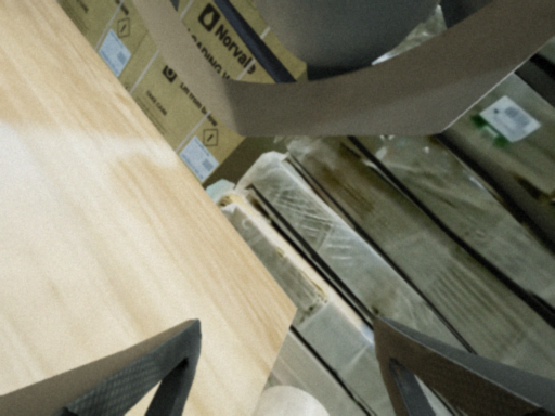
Describe the move, relative to the hand, that would put the fingertips at the spot at pixel (255, 413).
[A] left 1.0 in, down 6.5 in, forward 4.0 in [B] right 1.0 in, up 6.5 in, forward 4.0 in [C] right 1.0 in, down 6.5 in, forward 4.0 in [D] left 1.0 in, up 6.5 in, forward 4.0 in
Answer: [A]
How far is it from the fingertips to the spot at pixel (274, 392)?
[A] 16.2 in [B] 34.8 in [C] 3.5 in [D] 7.6 in
Answer: [D]
